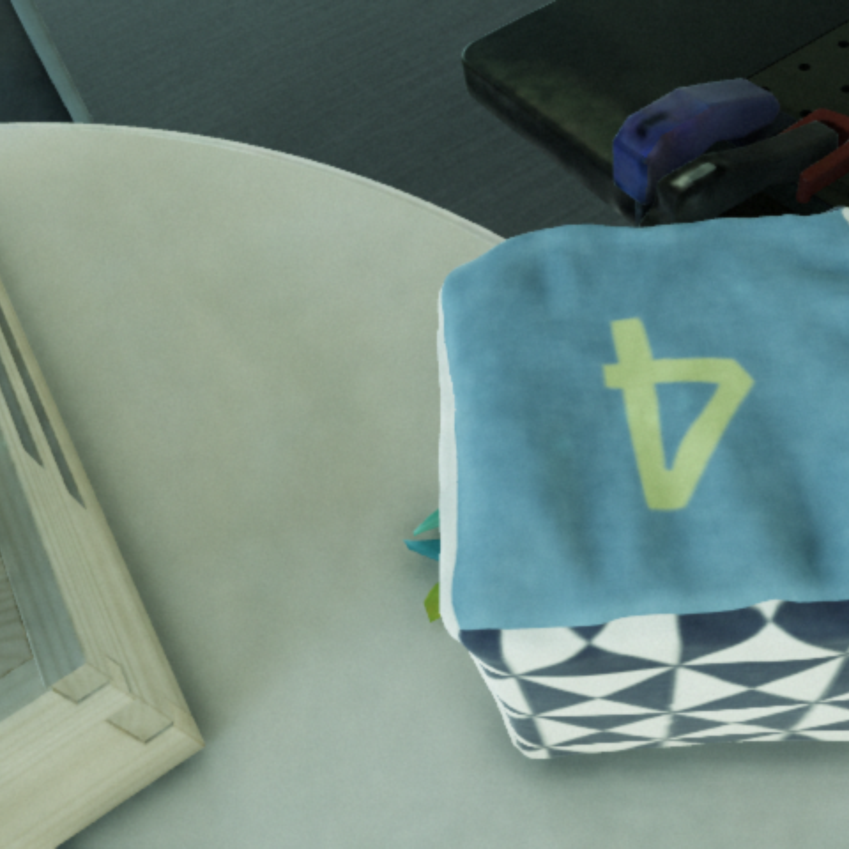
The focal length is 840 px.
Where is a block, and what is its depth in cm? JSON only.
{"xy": [789, 552], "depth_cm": 11.6}
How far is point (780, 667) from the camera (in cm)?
12.5
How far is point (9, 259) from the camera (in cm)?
32.8
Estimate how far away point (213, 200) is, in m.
0.33
